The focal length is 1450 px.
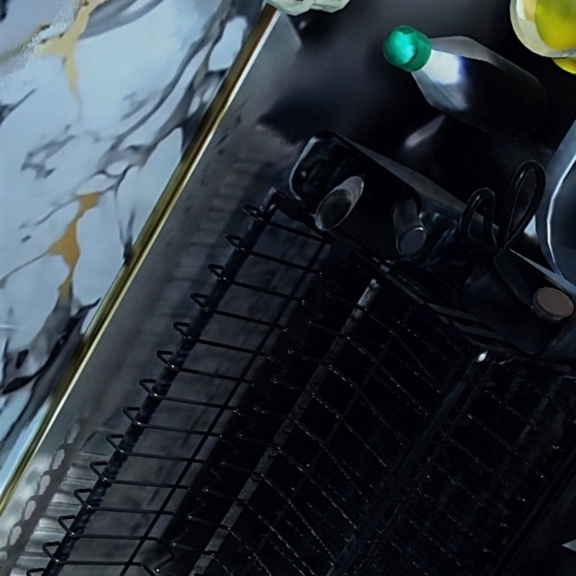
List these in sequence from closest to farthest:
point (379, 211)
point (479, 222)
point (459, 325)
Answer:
point (459, 325)
point (479, 222)
point (379, 211)

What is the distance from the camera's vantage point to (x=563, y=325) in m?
1.034

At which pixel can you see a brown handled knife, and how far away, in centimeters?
(544, 298), 97.8 centimeters

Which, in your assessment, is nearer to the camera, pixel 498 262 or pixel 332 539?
pixel 498 262

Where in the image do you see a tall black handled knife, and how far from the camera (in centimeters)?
[328,216], 92.9 centimeters

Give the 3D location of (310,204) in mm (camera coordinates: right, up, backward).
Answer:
(17, 64, -1108)

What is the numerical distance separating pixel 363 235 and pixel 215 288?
12.2 cm

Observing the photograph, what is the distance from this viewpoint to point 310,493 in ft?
4.548

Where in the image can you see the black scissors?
(504,241)

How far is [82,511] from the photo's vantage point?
117.0cm

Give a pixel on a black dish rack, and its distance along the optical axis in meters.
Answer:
(349, 551), 1.026 meters

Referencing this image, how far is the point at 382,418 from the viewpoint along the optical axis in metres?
1.128

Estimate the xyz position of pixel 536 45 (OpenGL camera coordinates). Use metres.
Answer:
(0.211, 0.206, -1.233)

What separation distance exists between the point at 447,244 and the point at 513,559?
1.010 ft

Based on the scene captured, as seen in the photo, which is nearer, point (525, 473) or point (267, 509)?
point (525, 473)

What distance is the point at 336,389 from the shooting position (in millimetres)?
1320

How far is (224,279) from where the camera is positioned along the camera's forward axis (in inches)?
43.59

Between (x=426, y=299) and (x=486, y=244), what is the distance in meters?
0.302

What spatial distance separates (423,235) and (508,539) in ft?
1.269

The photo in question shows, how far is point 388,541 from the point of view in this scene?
1332 millimetres

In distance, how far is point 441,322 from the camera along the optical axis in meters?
1.009

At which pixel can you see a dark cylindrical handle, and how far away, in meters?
[406,207], 1.021 meters

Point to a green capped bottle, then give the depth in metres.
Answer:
(484,80), 1.202 metres
